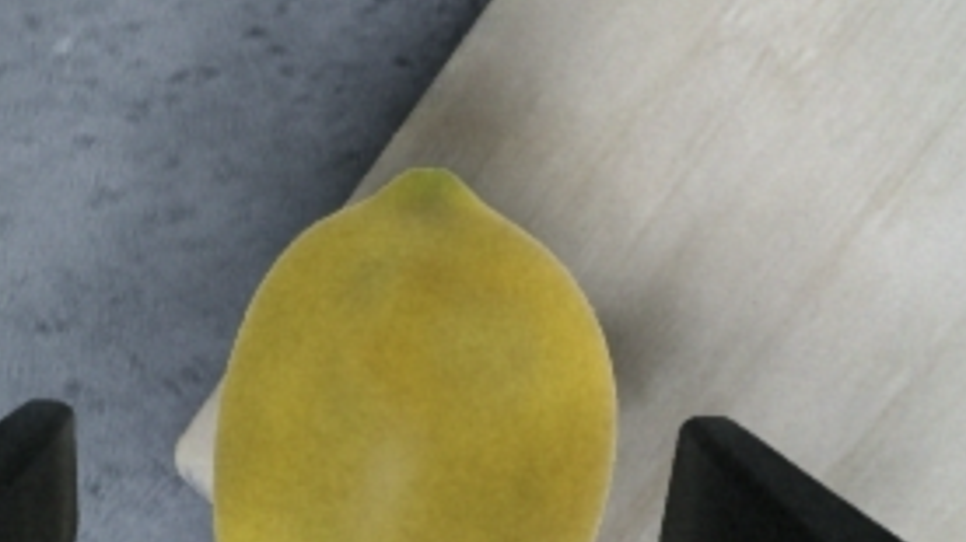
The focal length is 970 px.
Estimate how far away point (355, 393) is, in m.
0.123
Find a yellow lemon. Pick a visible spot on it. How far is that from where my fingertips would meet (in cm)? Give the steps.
Where the fingertips would meet: at (370, 468), depth ≈ 12.2 cm
Yellow lemon: at (386, 389), depth ≈ 12.2 cm
Forward = object depth - fingertip depth = 12.2 - 12.2 = 0.0 cm
Right of the fingertips ≈ 0.2 cm
Down from the fingertips ≈ -1.0 cm
Distance = sqrt(forward^2 + right^2 + down^2) = sqrt(0.0^2 + 0.2^2 + (-1.0)^2) = 1.0 cm
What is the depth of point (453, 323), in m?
0.126
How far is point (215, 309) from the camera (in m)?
0.219
